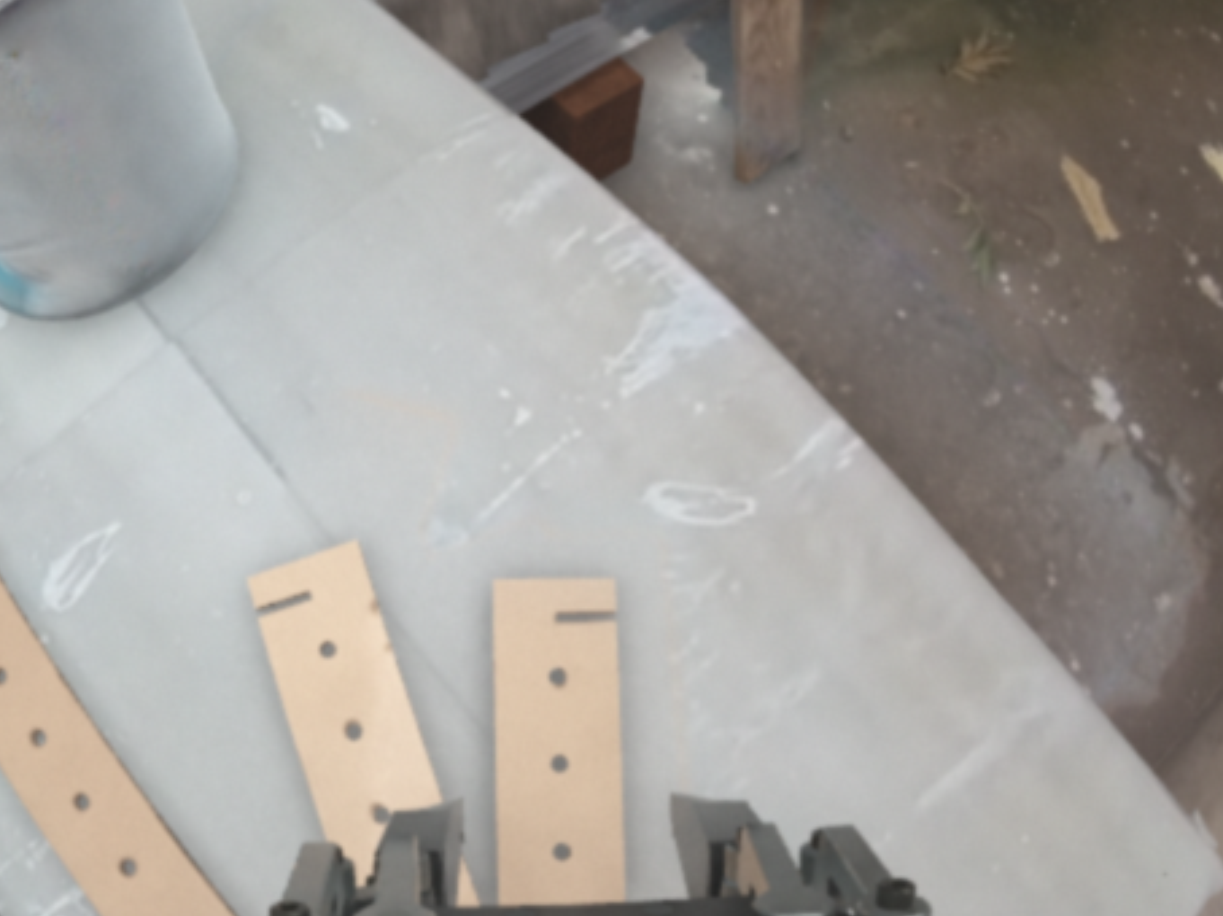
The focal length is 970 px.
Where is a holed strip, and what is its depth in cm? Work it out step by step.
Position in the image: (550, 728)
Opposite edges: (496, 742), (619, 740)
Size in pixels = sqrt((619 - 496)^2 + (742 - 740)^2) = 123 px
True size: about 3.4 cm
Depth = focal length * true size / size in pixels = 970 * 3.4 / 123 = 26.8 cm
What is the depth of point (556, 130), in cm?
100.6
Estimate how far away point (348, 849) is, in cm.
25.4
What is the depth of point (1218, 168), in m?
1.16
